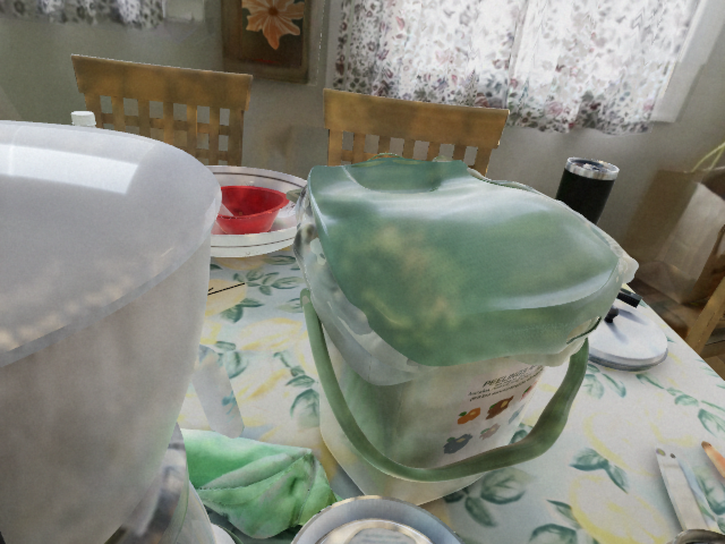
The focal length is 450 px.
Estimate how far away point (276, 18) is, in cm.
151.8
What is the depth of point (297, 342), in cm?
55.7
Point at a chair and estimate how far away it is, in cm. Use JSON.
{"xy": [168, 77], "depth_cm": 114.6}
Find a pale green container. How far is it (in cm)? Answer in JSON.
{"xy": [330, 290], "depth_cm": 26.3}
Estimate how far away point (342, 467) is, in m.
0.404
